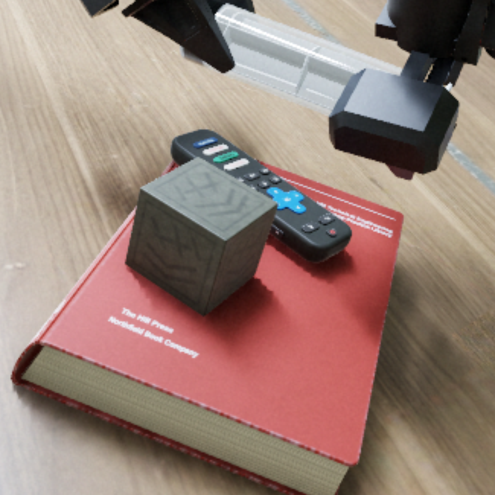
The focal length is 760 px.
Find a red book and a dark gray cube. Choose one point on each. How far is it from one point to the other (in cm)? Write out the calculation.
Red book: pixel (299, 396), depth ≈ 37.4 cm
Dark gray cube: pixel (195, 238), depth ≈ 38.4 cm
Gap in the image plane ≈ 9.3 cm
Depth gap = 38.4 - 37.4 = 1.0 cm
Distance = √(gap in the image plane² + depth gap²) = √(9.3² + 1.0²) = 9.4 cm
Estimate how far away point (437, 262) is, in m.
0.568
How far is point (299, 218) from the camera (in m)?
0.467
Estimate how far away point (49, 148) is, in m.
0.564
